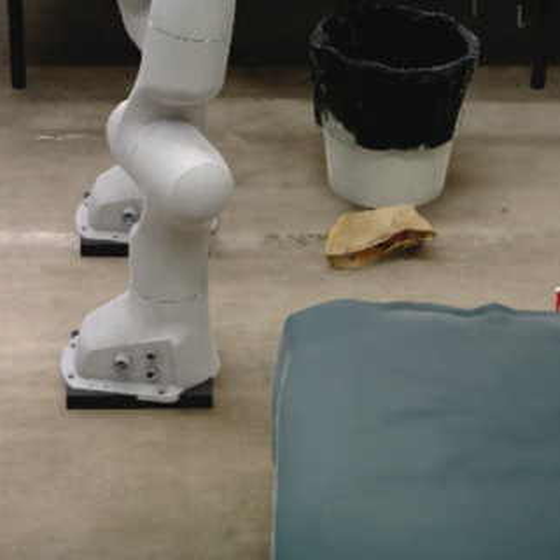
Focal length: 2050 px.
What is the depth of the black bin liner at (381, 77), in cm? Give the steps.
True size ≈ 26.6 cm
Edges: (309, 74), (469, 82)
Apparent size = √((469 - 309)² + (82 - 74)²) = 160 px
Distance = focal length · true size / apparent size = 2050 · 26.6 / 160 = 340.8 cm
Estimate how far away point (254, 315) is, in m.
3.099
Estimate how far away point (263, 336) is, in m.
3.051
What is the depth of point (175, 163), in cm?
266.8
